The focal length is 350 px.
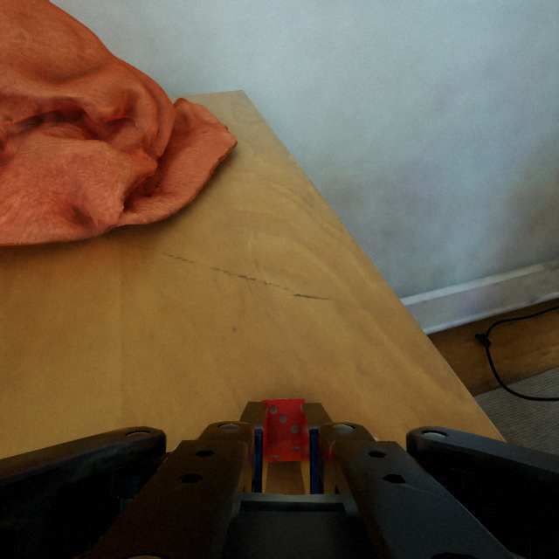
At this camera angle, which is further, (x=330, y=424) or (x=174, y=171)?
(x=174, y=171)

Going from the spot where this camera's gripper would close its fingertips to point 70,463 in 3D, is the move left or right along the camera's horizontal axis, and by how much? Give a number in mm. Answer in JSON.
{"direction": "left", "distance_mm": 38}

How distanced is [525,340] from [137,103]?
4.085 ft

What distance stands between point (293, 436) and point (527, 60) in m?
0.752

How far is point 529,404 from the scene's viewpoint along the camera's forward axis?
944 millimetres

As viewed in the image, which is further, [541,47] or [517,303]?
[517,303]

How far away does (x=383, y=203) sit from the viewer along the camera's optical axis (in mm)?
712

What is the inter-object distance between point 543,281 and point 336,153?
935 mm

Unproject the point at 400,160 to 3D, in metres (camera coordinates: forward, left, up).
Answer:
(0.652, -0.222, 0.219)

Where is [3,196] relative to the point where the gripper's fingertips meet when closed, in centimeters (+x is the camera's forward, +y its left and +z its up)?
(6.9, 15.2, 9.9)

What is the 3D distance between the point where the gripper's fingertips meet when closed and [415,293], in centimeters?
93.6

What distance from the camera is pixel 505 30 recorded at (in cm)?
54.2

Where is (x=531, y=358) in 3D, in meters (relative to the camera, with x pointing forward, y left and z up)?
(1.050, -0.747, -0.234)

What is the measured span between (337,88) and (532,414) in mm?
946

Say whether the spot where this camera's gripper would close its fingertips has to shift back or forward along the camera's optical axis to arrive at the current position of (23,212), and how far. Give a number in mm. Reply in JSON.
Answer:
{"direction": "forward", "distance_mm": 73}

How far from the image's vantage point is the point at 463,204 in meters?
0.789

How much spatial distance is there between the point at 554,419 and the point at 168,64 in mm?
1160

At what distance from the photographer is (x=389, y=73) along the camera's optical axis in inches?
21.03

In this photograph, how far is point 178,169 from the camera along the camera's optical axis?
0.868 feet

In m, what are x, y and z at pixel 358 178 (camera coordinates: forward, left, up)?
(0.651, -0.145, 0.185)

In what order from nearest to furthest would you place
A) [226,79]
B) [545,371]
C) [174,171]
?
[174,171] < [226,79] < [545,371]

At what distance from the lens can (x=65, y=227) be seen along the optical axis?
214mm

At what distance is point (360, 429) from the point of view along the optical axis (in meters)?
0.081

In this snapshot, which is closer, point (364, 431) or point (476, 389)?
point (364, 431)

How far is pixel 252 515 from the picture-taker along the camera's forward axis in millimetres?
48

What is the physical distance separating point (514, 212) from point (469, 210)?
15.4cm

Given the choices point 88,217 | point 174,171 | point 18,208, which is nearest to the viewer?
point 18,208
